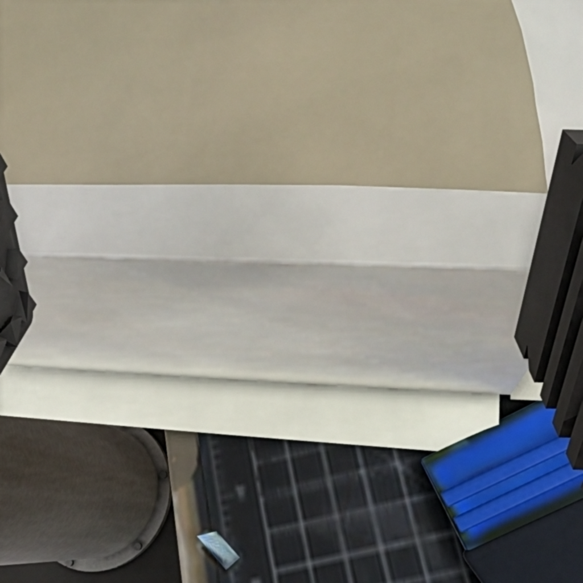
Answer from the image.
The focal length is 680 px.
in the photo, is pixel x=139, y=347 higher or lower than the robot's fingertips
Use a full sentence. In the photo, pixel x=139, y=347 appears lower than the robot's fingertips.
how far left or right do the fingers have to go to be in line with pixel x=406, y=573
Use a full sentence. The horizontal offset in the image from the tool tip to pixel x=406, y=573 is 30 millimetres to the right.
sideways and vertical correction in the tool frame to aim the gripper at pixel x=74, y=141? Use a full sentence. The sideways and vertical offset from the gripper's axis to pixel x=74, y=141 is 41 millimetres to the left and 11 millimetres down.
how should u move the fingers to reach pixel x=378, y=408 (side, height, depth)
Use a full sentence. To touch pixel x=378, y=408, the robot must shift its gripper 24 millimetres to the right, 98 millimetres down and 85 millimetres forward.
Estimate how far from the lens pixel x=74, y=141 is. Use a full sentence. Pixel x=74, y=141 is at a depth of 128 millimetres.
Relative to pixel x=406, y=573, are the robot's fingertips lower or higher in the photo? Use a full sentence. In the photo, the robot's fingertips appear higher than pixel x=406, y=573.
